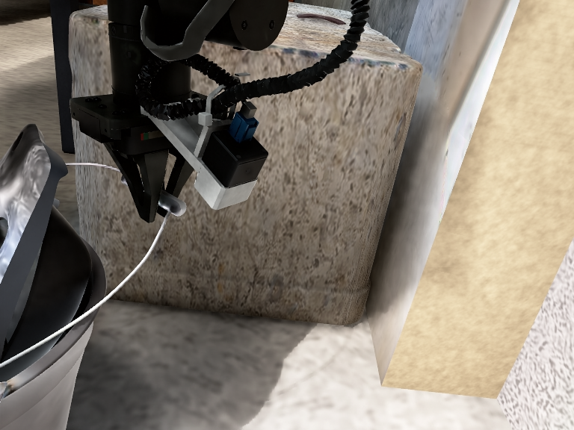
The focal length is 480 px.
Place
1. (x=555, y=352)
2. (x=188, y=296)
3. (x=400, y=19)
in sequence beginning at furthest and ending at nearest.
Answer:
(x=400, y=19), (x=188, y=296), (x=555, y=352)

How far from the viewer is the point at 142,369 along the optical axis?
1.955 ft

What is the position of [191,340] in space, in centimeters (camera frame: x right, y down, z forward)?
(-13.1, 17.2, 65.2)

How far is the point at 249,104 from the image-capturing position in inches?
11.49

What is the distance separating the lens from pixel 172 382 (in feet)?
1.916

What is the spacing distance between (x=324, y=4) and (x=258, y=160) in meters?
1.889

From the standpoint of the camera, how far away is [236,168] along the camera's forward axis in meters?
0.295

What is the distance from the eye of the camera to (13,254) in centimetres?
30.9

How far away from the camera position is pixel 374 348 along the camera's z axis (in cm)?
68.8

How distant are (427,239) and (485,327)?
0.139m

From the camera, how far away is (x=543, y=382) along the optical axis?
0.545 m

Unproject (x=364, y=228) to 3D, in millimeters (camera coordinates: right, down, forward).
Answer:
(105, 19, 643)

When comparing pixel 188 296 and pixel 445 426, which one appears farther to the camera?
pixel 188 296

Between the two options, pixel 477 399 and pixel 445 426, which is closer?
pixel 445 426

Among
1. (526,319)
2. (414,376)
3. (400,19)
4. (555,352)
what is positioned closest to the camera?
(555,352)

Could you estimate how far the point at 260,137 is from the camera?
0.583 metres

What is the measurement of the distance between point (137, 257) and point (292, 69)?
0.334 meters

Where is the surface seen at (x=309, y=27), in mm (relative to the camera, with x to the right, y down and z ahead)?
(34, -293, 743)

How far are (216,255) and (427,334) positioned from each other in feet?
0.972

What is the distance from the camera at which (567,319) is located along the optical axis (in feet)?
1.700

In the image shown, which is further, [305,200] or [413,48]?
[413,48]

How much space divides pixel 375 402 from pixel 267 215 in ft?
0.904

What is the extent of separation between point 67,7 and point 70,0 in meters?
0.016
